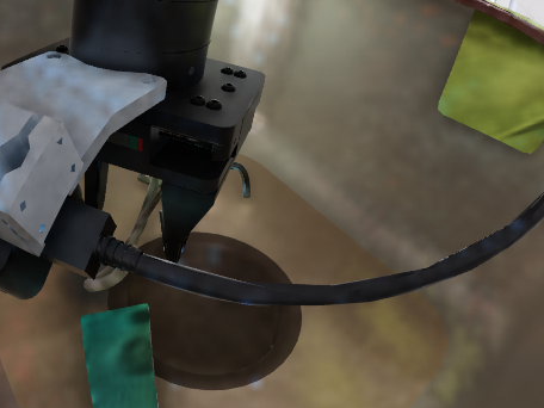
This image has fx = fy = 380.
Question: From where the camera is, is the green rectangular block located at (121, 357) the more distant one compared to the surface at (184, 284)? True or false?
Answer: True.

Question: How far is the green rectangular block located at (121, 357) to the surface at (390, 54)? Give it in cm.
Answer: 22.9

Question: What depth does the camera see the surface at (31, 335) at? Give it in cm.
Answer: 14.2

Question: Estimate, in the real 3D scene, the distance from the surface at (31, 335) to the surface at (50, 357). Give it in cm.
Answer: 1.5

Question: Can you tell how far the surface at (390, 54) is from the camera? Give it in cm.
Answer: 22.4

